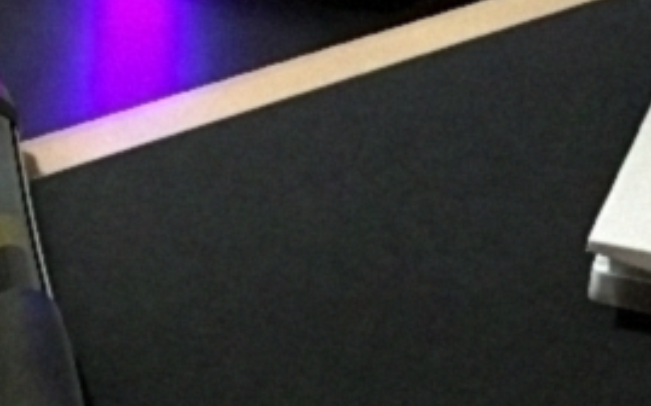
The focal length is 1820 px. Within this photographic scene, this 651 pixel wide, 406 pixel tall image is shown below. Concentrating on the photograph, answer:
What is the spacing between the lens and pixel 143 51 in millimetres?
444

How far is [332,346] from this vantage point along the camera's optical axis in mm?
252

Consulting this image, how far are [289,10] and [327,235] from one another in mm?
201

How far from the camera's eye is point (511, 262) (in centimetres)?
27.8

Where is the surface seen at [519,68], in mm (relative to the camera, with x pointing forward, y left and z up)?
(353, -37, 25)

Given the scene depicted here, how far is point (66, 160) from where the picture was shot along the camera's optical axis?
1.026 feet

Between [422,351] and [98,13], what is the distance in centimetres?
23.7

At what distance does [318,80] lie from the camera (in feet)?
1.157

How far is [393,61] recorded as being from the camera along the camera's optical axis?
1.195ft

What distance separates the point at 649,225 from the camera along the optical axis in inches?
10.31

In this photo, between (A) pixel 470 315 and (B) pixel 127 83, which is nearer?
(A) pixel 470 315

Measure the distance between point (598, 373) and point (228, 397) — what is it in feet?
0.168

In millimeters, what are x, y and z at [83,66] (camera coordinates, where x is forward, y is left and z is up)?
(434, 58, 33)

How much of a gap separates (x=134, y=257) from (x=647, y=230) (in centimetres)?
7.5

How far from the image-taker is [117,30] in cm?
45.7
